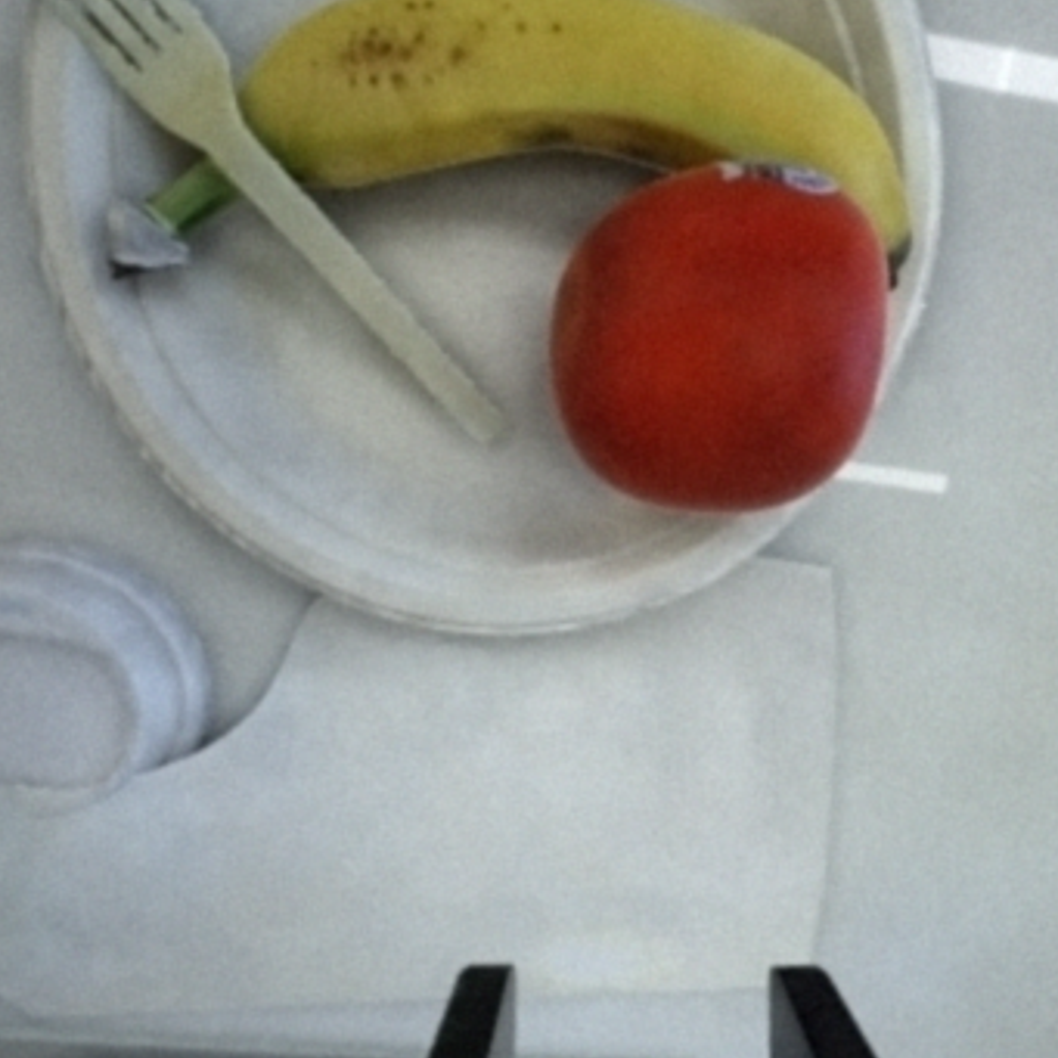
(1) Set the gripper width for the red apple at (727, 361): how wide is it, in cm? Digits only.
Solution: 6.6
(2) Of the small cup lid at (125, 671) and the yellow banana at (690, 107), which lies nearer to the camera?
Solution: yellow banana
(3) If you stretched a string from the red apple at (727, 361) straight to the small cup lid at (125, 671), how long would it be, in cm? Digits only.
Solution: 18.7
